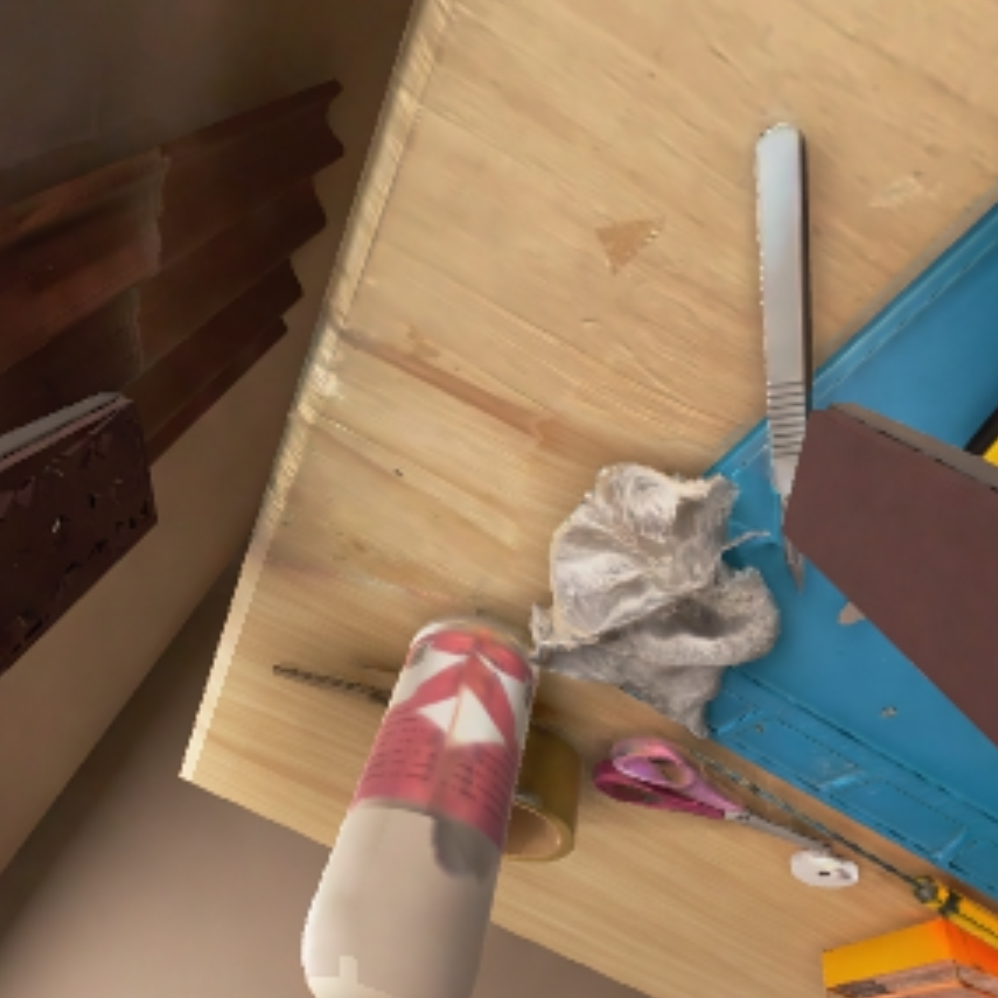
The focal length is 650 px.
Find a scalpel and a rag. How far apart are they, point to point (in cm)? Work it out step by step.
Scalpel: at (782, 369), depth ≈ 17.8 cm
Rag: at (635, 551), depth ≈ 21.0 cm
Difference in the image plane ≈ 6.0 cm
Depth difference = 21.0 − 17.8 = 3.2 cm
Total distance = √(difference in the image plane² + depth difference²) = √(6.0² + 3.2²) = 6.8 cm
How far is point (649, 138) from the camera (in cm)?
15.8
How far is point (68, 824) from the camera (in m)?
0.942
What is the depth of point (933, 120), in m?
0.143
